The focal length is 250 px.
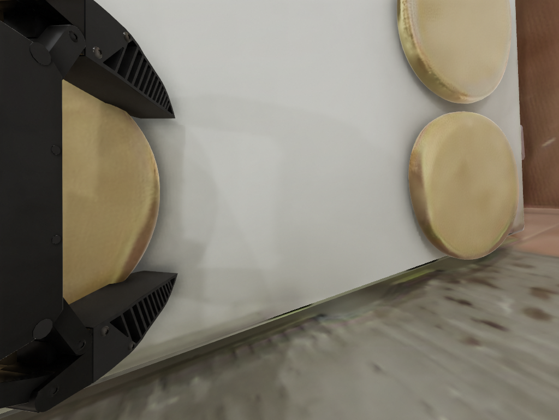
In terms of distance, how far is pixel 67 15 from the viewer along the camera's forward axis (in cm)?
8.3

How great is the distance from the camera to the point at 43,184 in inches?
2.53

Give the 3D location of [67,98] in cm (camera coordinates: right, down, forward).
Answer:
(-10.7, -5.6, 12.5)

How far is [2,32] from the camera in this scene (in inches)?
2.15

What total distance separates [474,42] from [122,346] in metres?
0.363

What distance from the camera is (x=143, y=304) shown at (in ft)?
0.404

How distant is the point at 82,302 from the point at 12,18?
11.1cm

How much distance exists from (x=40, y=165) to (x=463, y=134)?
0.977ft

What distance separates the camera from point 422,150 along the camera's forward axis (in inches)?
8.66

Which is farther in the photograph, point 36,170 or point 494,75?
point 494,75

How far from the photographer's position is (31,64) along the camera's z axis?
0.199 ft

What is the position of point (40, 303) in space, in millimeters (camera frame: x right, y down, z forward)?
(-63, 25, 65)

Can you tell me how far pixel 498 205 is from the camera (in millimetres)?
259

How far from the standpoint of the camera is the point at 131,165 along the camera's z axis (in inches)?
5.38

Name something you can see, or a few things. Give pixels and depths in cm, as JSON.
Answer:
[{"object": "yellow dough disc", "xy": [468, 202], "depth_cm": 24.1}]

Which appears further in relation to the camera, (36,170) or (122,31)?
(122,31)

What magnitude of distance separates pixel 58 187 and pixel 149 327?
0.091 m

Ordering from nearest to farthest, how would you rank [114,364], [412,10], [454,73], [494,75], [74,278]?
[114,364]
[74,278]
[412,10]
[454,73]
[494,75]
